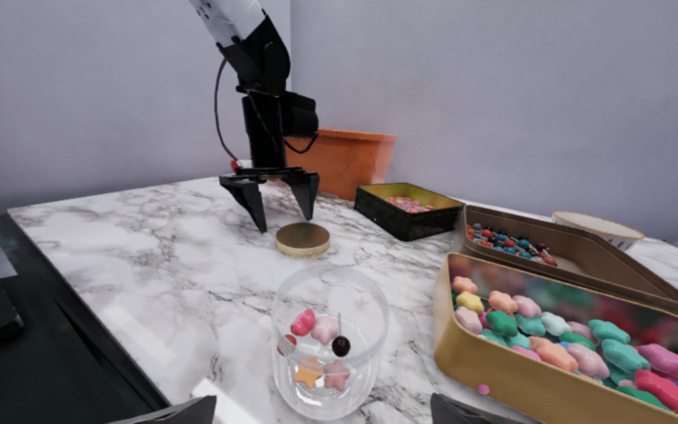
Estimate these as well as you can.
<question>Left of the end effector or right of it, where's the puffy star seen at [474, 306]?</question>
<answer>Right.</answer>
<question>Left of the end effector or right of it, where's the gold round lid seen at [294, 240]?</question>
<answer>Left.</answer>
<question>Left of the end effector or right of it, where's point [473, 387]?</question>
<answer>Right.</answer>
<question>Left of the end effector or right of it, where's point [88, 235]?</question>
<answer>Left.</answer>
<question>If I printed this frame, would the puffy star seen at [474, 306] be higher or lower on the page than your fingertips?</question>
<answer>In the frame, the puffy star seen at [474, 306] appears higher than the fingertips.</answer>
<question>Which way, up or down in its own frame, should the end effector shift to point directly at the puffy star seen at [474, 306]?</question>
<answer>Move down.</answer>
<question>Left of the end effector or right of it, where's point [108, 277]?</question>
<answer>Left.</answer>
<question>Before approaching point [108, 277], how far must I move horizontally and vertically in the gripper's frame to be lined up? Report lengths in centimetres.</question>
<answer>You'd move 24.1 cm left and 2.1 cm down.</answer>
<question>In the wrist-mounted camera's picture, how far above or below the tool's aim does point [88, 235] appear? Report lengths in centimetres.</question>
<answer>Estimate: 0.9 cm up.</answer>
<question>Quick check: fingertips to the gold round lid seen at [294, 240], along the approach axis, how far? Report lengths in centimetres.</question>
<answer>21.4 cm in the pointing direction.</answer>
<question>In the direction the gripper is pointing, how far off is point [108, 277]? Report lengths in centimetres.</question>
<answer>It's 13.5 cm.</answer>
